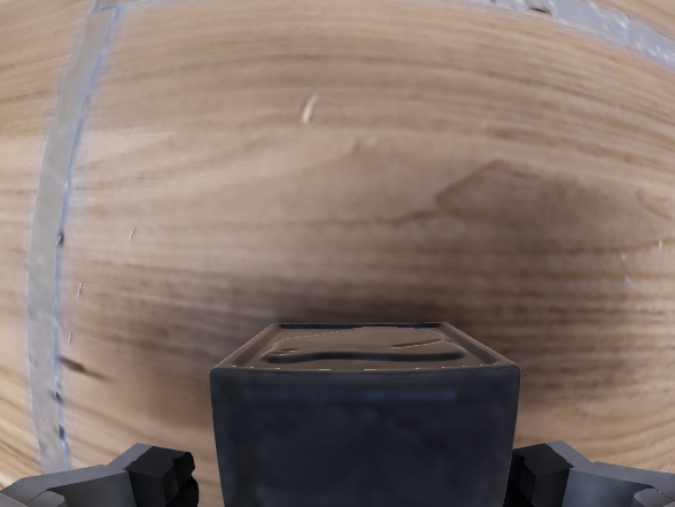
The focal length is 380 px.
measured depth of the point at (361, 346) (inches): 3.1
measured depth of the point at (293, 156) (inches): 4.5
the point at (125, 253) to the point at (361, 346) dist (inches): 3.5
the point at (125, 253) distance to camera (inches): 4.6
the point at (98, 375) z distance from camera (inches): 4.6
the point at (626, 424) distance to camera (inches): 4.2
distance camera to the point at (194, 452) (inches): 4.5
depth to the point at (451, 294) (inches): 4.4
